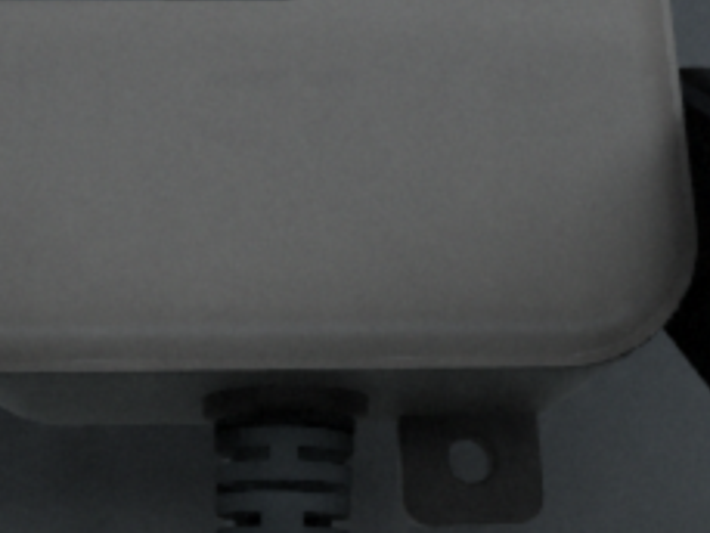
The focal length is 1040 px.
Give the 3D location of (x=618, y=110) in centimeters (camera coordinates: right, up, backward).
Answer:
(2.2, 1.3, -8.9)

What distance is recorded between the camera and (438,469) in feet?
0.34

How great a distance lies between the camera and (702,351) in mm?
86

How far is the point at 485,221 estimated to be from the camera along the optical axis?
0.280 feet

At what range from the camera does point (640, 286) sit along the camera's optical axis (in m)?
0.09

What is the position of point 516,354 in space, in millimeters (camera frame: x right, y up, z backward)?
(13, -7, -83)

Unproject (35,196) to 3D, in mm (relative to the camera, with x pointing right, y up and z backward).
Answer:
(-26, 6, -84)

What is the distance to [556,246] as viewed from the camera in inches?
3.35

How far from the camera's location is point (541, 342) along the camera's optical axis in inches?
3.28

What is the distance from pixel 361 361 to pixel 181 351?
0.01 m

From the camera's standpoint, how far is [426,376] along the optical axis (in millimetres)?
85

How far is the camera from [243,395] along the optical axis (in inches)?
3.45

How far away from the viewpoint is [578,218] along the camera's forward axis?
3.38 inches
